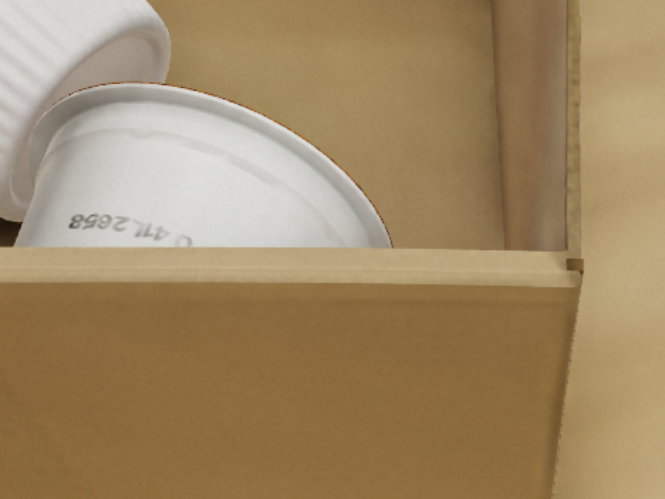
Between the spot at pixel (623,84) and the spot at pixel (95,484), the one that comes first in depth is the spot at pixel (95,484).
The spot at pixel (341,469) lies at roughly 14.4 in from the camera.
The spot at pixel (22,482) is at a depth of 14.5 in.
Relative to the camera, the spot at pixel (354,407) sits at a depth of 14.2 in.
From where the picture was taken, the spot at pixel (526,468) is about 14.4 in away.
